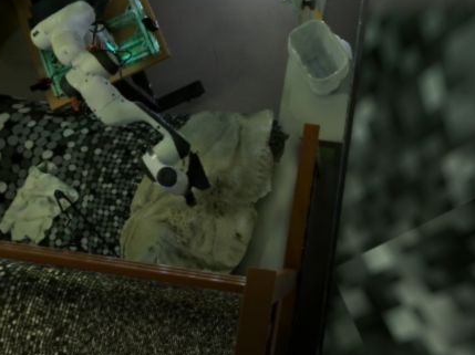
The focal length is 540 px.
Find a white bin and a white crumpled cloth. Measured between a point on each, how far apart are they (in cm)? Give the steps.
White bin: pixel (308, 56), depth ≈ 249.0 cm
White crumpled cloth: pixel (41, 200), depth ≈ 226.1 cm
Offset across the image ≈ 127.1 cm
Depth offset = 249.0 - 226.1 = 22.9 cm
Total distance = √(offset across the image² + depth offset²) = √(127.1² + 22.9²) = 129.1 cm
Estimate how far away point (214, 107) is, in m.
3.197
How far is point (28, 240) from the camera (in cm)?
227.8
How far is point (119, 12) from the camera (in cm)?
255.4
